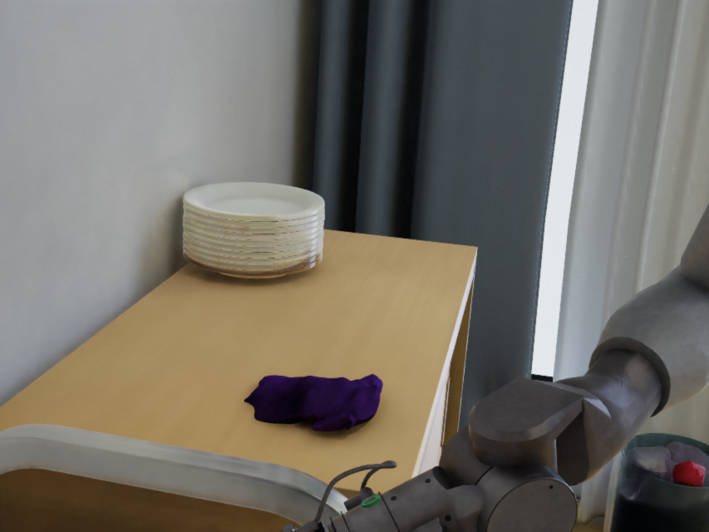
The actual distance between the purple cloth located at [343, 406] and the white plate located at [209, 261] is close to 45.4 centimetres.
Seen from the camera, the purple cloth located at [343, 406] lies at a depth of 88.2 centimetres.
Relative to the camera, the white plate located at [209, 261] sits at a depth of 127.2 centimetres.
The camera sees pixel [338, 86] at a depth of 180.3 centimetres.
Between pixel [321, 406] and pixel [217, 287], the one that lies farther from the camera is pixel [217, 287].
